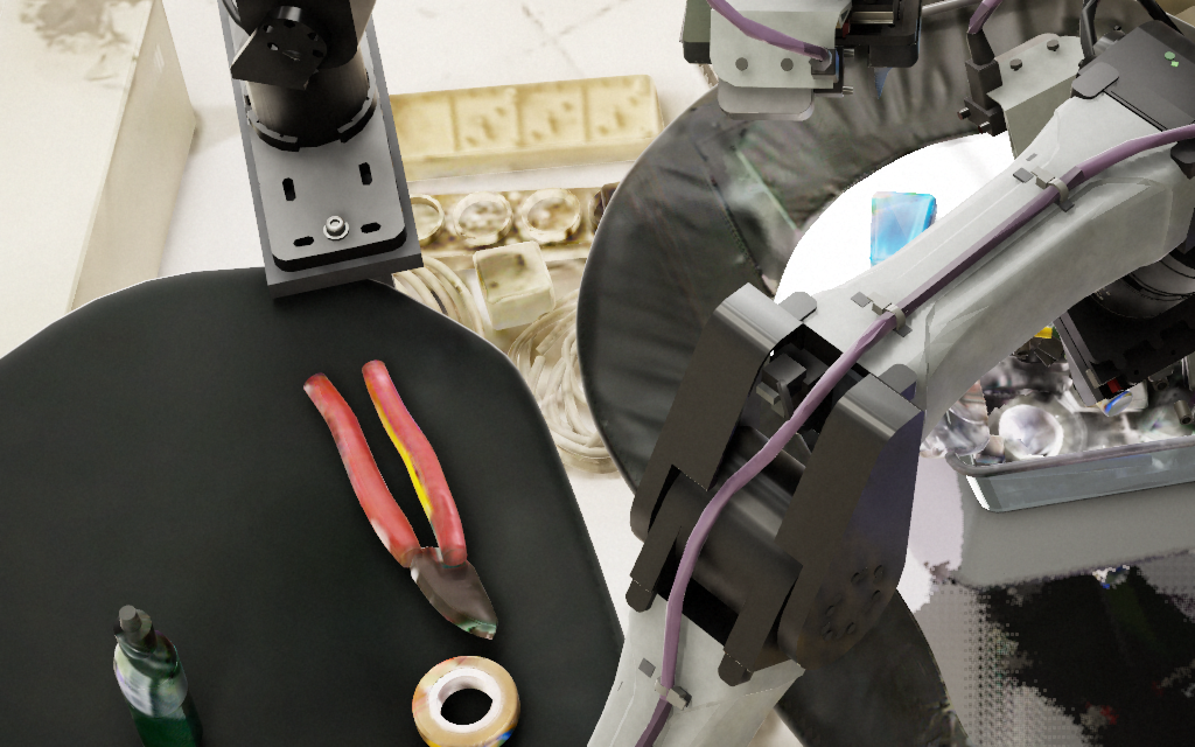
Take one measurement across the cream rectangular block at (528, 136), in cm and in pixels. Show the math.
Real span: about 5.7 cm
Edges: (523, 84), (532, 170)
Span in pixels = sqrt((532 - 523)^2 + (170 - 84)^2) = 86 px
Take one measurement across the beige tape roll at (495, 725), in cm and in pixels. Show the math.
Real span: about 5.1 cm
Edges: (413, 701), (519, 701)
Span in pixels = 519 - 413 = 106 px
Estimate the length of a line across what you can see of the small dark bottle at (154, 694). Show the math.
Real span: about 3.0 cm
Edges: (127, 705), (187, 683)
Span in pixels = sqrt((187 - 127)^2 + (705 - 683)^2) = 64 px
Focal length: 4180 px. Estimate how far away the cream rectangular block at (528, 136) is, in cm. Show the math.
Depth = focal length * real span / span in pixels = 4180 * 5.7 / 86 = 277.0 cm
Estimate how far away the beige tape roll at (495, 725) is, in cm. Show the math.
Depth = focal length * real span / span in pixels = 4180 * 5.1 / 106 = 201.1 cm
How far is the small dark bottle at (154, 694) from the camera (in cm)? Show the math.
Depth = focal length * real span / span in pixels = 4180 * 3.0 / 64 = 195.9 cm
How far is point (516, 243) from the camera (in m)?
2.614
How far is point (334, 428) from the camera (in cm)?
209.1
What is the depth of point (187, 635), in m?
2.047
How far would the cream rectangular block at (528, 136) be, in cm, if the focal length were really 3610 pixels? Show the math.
Depth = focal length * real span / span in pixels = 3610 * 5.7 / 86 = 239.3 cm
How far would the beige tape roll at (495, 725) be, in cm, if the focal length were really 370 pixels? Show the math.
Depth = focal length * real span / span in pixels = 370 * 5.1 / 106 = 17.8 cm
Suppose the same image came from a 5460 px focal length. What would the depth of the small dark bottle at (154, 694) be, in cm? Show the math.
Depth = focal length * real span / span in pixels = 5460 * 3.0 / 64 = 255.9 cm
